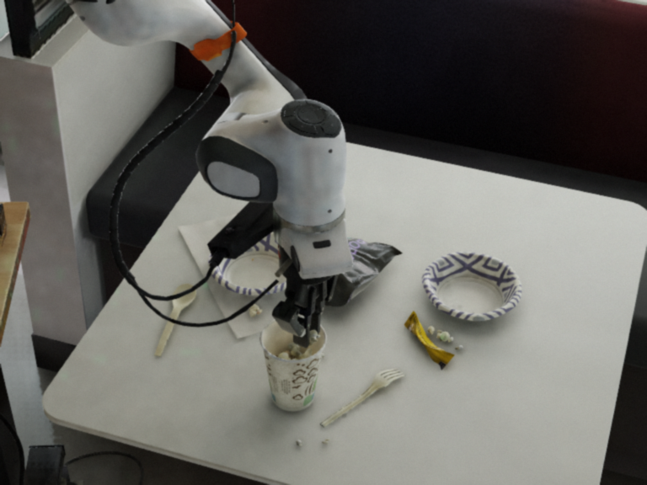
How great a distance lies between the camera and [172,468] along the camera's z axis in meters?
2.521

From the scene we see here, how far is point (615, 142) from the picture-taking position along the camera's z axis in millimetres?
2504

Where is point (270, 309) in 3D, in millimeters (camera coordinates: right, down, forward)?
(-80, 101, 1817)

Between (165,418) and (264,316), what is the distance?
0.795 ft

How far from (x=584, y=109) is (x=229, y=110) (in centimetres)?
124.5

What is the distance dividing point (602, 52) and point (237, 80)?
118.8cm

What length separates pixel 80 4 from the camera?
52.28 inches

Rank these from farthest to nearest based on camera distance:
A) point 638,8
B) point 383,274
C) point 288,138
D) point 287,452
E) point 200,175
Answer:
point 638,8, point 200,175, point 383,274, point 287,452, point 288,138

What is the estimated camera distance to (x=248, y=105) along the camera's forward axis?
144.0cm

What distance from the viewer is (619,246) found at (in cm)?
195.1

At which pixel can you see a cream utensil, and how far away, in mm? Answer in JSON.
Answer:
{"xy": [384, 382], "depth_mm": 1689}

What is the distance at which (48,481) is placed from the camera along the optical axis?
2.311 meters

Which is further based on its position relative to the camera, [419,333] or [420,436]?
[419,333]

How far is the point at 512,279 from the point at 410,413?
11.68 inches

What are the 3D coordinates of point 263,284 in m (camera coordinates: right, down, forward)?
(-0.093, 0.065, 1.859)

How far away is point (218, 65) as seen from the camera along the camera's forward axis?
1.469 m

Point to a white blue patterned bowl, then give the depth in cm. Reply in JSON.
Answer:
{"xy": [448, 282], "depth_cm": 187.0}

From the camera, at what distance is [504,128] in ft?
8.415

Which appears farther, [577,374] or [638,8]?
[638,8]

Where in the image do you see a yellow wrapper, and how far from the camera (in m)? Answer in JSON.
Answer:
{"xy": [442, 361], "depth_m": 1.734}
